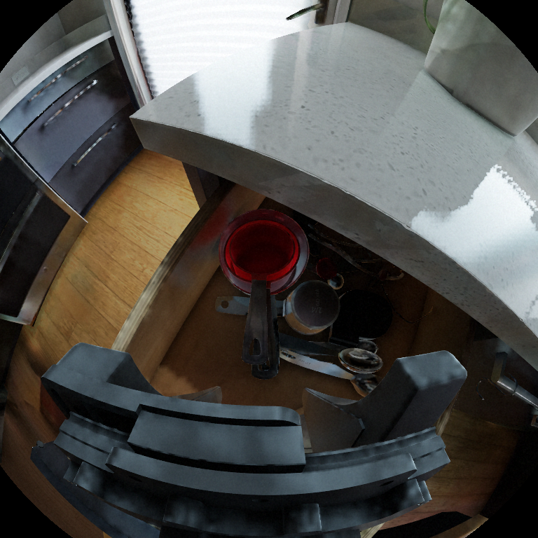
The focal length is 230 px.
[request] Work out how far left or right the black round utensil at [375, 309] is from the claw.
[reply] right: 11.8 centimeters
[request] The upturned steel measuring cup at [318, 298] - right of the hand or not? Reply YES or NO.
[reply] YES
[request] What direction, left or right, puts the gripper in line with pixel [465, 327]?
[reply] right
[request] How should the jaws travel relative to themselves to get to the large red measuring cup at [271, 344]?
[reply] right: 0.7 centimeters; up: 1.3 centimeters; forward: 4.0 centimeters
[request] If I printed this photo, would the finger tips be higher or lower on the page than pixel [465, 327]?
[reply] lower
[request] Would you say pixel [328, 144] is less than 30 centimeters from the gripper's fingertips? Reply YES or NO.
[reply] YES
